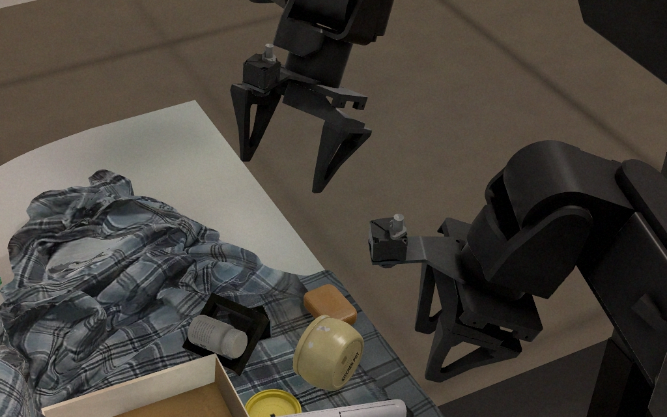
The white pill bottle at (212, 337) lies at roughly 106 centimeters from the camera.
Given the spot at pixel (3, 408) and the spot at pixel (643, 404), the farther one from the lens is the spot at pixel (643, 404).
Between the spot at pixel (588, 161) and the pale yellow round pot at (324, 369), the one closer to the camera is the spot at pixel (588, 161).
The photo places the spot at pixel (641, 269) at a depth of 67 centimeters.
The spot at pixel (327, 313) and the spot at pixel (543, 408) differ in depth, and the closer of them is the spot at pixel (327, 313).
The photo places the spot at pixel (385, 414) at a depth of 101 centimeters.
